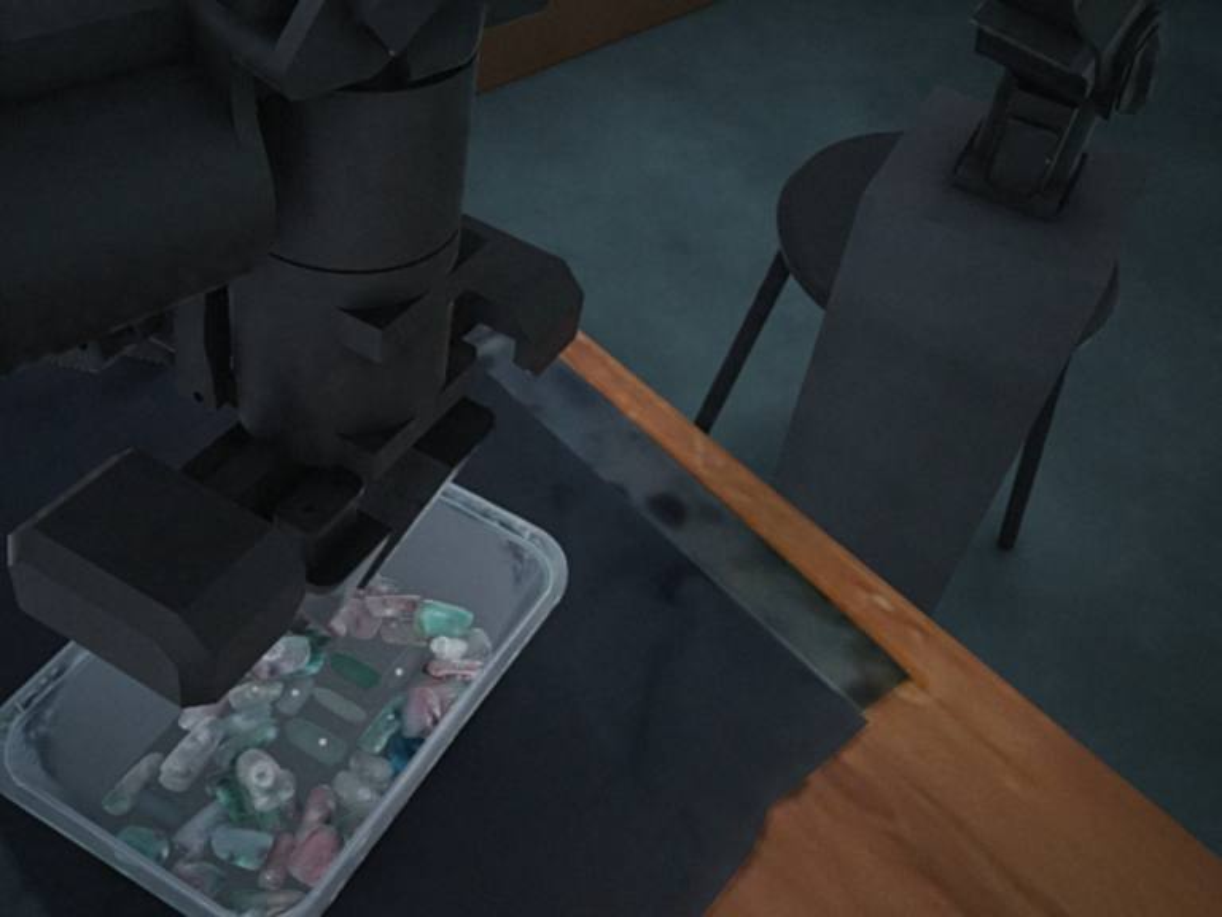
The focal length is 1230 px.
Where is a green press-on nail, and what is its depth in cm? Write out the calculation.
Pixel: (352, 669)
Edges: (330, 657), (376, 683)
Size in the image = √((376 - 330)² + (683 - 657)²) = 53 px
Actual size ≈ 2.0 cm
Depth = focal length · actual size / size in the image = 1230 · 2.0 / 53 = 46.4 cm
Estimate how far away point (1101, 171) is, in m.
0.73
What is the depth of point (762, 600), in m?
0.50
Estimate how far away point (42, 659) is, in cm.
44.4
